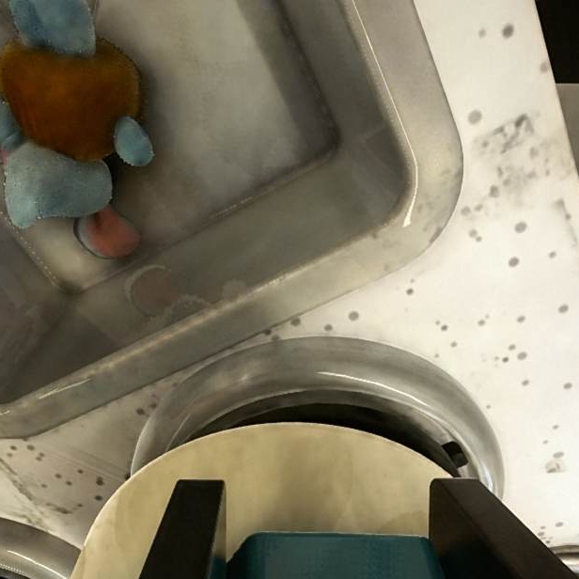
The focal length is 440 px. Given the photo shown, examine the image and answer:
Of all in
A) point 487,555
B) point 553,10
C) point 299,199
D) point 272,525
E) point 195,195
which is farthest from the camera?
point 553,10

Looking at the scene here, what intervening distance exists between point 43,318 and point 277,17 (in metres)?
0.150

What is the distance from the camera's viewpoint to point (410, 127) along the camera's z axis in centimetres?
11.2

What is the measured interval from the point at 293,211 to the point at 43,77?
9.0cm

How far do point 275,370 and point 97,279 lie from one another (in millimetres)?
110

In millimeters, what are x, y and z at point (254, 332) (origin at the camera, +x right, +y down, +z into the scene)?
(-11, 13, 138)

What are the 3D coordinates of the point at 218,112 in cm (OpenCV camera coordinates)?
(-2.8, -6.9, 17.0)

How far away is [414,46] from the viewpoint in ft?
0.346

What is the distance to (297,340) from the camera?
13.8 cm

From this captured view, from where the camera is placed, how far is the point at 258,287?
0.427ft

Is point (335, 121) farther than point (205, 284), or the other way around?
point (335, 121)

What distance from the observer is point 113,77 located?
14.2cm

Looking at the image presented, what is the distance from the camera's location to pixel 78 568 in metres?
0.100

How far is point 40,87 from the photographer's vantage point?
0.436 feet

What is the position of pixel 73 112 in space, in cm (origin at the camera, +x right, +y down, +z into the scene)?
(-7.0, -5.8, 14.0)

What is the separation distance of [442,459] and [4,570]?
0.585ft

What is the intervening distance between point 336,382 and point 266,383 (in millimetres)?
21

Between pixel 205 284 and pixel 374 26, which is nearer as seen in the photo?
pixel 374 26

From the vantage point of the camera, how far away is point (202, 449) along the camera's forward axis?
104 millimetres

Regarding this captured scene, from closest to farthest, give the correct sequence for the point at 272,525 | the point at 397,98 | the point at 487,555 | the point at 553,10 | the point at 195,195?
the point at 487,555, the point at 272,525, the point at 397,98, the point at 195,195, the point at 553,10

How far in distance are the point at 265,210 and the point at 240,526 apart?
0.115m

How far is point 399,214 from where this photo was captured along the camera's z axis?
0.122 metres

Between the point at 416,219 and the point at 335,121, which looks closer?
the point at 416,219
